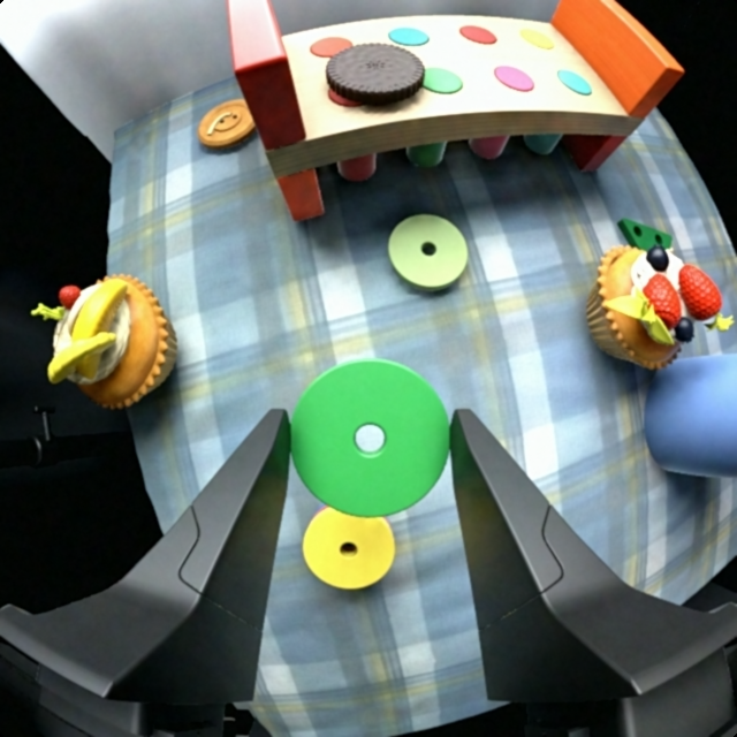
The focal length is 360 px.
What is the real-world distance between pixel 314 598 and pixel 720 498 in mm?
312

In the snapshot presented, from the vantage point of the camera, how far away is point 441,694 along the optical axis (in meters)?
0.163

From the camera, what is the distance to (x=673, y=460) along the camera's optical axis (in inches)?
6.12

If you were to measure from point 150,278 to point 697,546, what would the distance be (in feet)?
1.435

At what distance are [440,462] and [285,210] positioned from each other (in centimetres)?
16.9

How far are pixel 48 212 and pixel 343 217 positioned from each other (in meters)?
0.475

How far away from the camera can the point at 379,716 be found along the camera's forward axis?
160 mm

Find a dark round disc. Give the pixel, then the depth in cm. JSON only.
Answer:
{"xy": [397, 80], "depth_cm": 11.9}

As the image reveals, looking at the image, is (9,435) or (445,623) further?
(9,435)

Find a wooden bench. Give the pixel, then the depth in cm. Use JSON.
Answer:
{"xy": [570, 77], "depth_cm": 13.0}

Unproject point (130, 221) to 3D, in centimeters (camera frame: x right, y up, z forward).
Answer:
(-16.3, 10.1, 19.3)

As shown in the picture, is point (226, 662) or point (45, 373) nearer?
point (226, 662)

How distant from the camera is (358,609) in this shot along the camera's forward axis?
0.170 m

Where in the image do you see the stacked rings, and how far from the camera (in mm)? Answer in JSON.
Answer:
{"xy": [356, 564], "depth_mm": 150}

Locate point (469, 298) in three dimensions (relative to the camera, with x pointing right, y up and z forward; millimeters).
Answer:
(54, 38, 185)

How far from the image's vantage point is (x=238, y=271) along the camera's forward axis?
0.187 m

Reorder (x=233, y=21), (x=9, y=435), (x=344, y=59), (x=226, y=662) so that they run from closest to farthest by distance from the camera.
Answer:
(x=226, y=662) < (x=233, y=21) < (x=344, y=59) < (x=9, y=435)

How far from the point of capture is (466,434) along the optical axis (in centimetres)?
7.7

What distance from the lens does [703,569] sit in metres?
0.166

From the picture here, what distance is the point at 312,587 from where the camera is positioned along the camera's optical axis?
0.171 metres

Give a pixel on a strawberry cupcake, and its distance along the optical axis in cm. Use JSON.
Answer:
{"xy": [622, 321], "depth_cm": 14.5}
